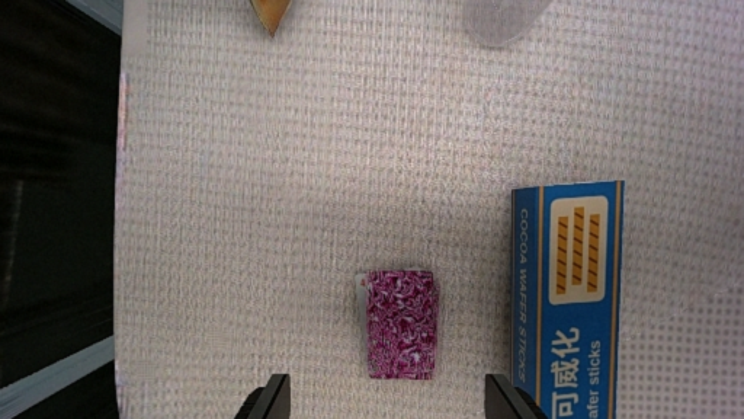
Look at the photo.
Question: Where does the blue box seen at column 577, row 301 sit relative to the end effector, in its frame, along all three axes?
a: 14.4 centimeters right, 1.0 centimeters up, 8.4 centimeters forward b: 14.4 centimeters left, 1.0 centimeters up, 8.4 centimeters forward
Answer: a

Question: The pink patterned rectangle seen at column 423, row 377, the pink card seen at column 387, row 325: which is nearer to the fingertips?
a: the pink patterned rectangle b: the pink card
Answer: b

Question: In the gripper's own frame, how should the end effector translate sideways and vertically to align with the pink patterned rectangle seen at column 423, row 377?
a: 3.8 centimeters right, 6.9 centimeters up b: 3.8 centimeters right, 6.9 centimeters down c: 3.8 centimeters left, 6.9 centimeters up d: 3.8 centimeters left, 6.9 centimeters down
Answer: b

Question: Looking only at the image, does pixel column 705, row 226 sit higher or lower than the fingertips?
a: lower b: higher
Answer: b

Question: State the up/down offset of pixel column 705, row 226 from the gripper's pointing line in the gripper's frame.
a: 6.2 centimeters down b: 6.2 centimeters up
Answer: b

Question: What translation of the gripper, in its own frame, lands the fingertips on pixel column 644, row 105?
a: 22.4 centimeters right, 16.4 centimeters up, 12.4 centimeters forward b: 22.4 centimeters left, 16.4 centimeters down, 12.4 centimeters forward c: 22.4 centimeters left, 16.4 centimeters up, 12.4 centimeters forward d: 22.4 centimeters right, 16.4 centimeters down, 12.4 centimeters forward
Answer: a

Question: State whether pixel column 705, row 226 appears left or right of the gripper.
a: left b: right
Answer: b

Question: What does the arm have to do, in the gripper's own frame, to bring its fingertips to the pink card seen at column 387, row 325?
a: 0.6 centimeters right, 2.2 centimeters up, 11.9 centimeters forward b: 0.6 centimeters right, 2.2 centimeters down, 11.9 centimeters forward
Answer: b

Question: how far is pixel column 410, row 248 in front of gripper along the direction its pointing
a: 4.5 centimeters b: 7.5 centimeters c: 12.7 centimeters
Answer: c

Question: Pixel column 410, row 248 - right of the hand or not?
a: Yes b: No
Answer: a

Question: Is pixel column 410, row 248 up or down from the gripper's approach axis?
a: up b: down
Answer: a

